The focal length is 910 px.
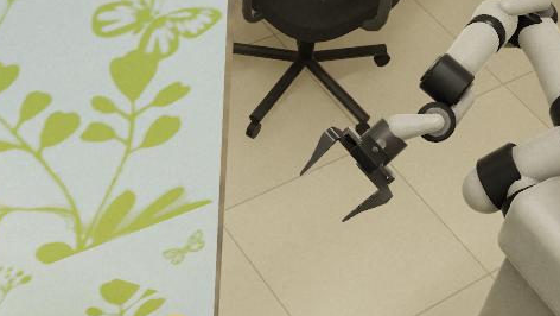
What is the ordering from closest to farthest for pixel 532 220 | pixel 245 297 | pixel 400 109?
1. pixel 532 220
2. pixel 245 297
3. pixel 400 109

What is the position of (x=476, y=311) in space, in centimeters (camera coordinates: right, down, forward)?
(57.3, 44.9, 261.1)

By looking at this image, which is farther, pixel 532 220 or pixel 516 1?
pixel 516 1

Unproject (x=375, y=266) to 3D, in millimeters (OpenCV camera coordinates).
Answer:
(284, 323, 2690)

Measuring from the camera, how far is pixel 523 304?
1.423 metres

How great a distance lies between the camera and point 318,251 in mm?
2711

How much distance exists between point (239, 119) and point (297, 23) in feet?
1.659

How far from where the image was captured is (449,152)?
9.901ft

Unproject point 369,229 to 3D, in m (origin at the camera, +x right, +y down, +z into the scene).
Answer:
(0.275, 0.220, 2.778)

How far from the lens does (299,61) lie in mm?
3058

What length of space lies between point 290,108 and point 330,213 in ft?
1.492

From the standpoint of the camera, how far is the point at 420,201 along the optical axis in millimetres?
2869

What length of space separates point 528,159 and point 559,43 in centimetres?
20.8

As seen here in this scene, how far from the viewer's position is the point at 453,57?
4.324ft

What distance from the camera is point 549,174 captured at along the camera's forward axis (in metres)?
1.346

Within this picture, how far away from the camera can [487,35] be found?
137.0 centimetres

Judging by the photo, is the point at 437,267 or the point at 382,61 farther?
the point at 382,61

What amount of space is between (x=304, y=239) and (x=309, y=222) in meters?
0.065

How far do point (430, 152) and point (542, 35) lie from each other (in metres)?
1.583

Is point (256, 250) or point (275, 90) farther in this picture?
point (275, 90)

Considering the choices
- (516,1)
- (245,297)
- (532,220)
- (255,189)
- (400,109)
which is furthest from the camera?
(400,109)

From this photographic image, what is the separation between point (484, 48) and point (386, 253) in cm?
144.4

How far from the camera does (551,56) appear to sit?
141.5 cm
